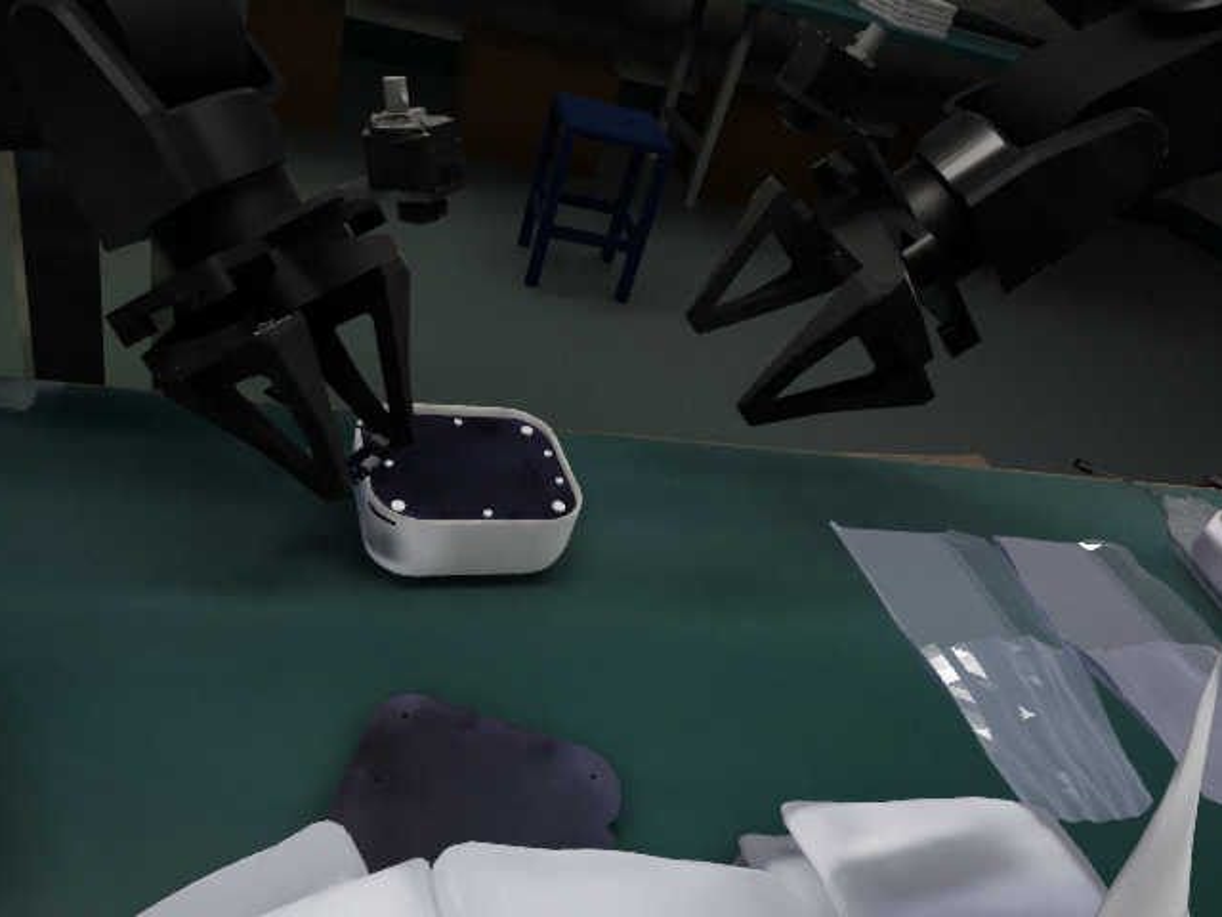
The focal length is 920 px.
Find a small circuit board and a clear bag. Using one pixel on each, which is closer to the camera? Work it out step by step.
Small circuit board: at (379, 455), depth ~ 40.2 cm
Clear bag: at (1005, 644), depth ~ 46.0 cm
Depths: 40.2 < 46.0
Answer: small circuit board
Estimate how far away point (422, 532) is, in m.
0.398
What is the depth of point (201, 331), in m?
0.354
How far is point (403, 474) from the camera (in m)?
0.423
